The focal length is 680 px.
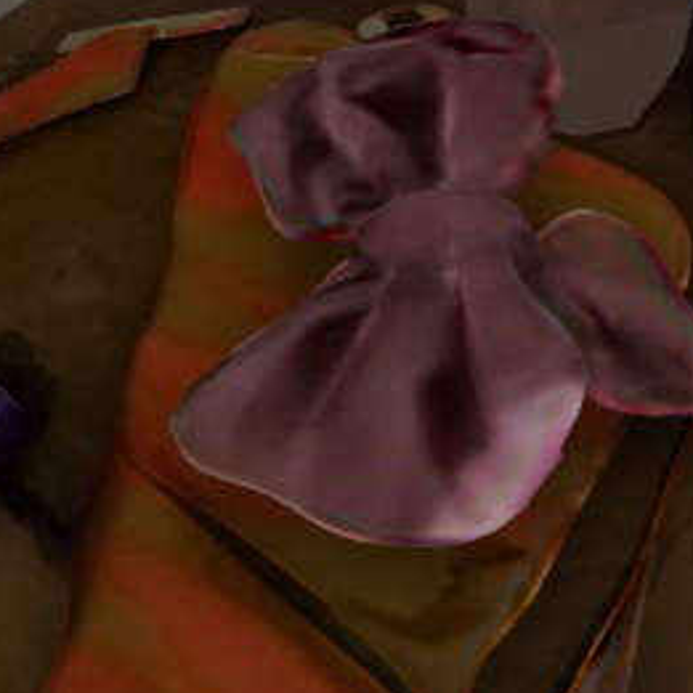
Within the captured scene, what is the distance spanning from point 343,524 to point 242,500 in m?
0.026

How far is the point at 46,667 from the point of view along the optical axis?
8.6 cm

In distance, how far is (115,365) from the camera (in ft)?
0.376

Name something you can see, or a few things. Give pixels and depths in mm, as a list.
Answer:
- pink fabric bow [394, 442]: 73 mm
- orange fabric scrap [110, 70]: 159 mm

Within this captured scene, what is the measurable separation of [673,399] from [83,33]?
0.193 m

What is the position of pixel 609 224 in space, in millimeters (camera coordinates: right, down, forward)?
(40, -18, 96)

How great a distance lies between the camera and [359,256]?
0.089 m

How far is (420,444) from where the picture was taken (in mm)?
73

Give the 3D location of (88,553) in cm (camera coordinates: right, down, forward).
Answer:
(-3.4, 2.9, 8.4)

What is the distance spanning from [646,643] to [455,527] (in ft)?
0.111

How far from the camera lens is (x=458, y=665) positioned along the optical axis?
0.077m

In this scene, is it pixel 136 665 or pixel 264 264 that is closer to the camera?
pixel 136 665

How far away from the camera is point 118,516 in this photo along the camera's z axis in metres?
0.089

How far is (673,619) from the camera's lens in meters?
0.078

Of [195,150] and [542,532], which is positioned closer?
[542,532]

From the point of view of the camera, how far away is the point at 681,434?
92mm

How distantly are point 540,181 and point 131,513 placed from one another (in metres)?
0.088

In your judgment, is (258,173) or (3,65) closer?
(258,173)
